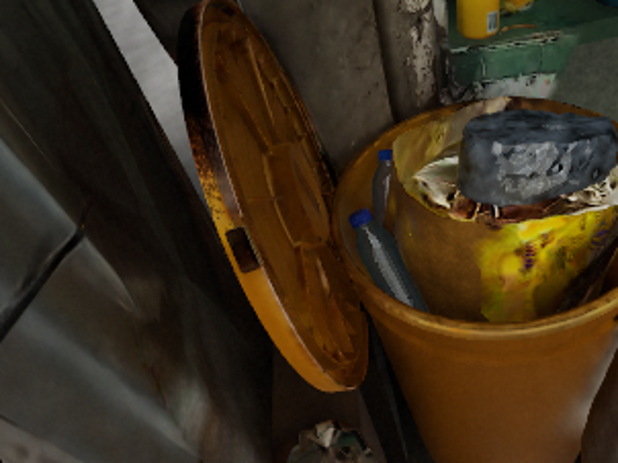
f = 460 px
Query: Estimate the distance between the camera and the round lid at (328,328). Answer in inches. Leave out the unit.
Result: 20.9
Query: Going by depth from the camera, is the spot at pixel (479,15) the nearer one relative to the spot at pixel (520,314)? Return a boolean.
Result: False
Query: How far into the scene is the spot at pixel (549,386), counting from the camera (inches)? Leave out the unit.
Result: 20.7
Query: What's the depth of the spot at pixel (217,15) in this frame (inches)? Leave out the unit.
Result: 19.8
